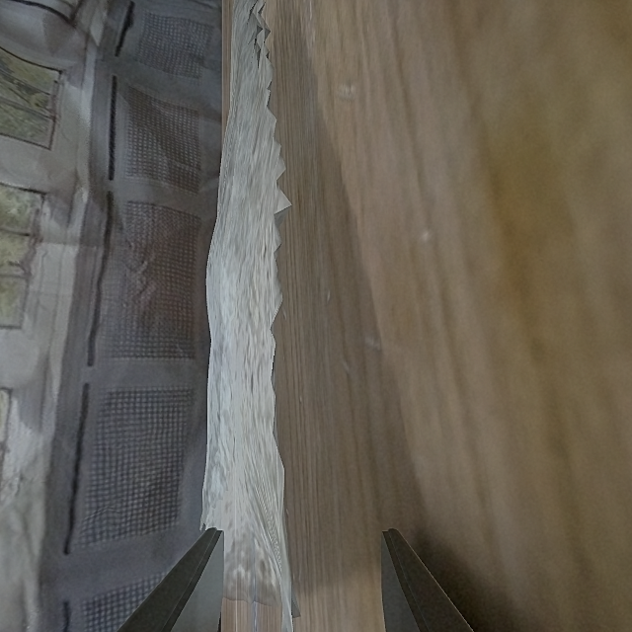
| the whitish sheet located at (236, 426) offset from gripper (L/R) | left 3.0 cm |
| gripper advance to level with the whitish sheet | 8.6 cm |
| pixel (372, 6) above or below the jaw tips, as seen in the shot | above |
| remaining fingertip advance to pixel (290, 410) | 8.4 cm |
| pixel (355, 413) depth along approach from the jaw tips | 2.6 cm |
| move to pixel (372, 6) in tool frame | right 1.6 cm, up 11.6 cm and forward 1.6 cm |
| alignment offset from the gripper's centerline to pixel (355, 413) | right 1.2 cm and up 2.0 cm |
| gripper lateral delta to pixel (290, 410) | left 0.8 cm |
